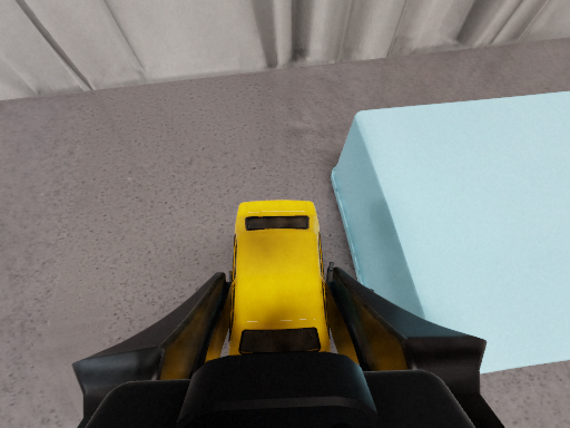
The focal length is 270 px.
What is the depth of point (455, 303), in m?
0.177
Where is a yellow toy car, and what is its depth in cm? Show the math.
Location: (286, 234)
Edge pixels: (231, 278), (323, 275)
Apparent size = √((323 - 231)² + (278 - 275)²) = 92 px
True size ≈ 4.0 cm
Depth = focal length × true size / apparent size = 270 × 4.0 / 92 = 11.7 cm
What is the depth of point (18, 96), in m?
0.415
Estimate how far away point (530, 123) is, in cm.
25.1
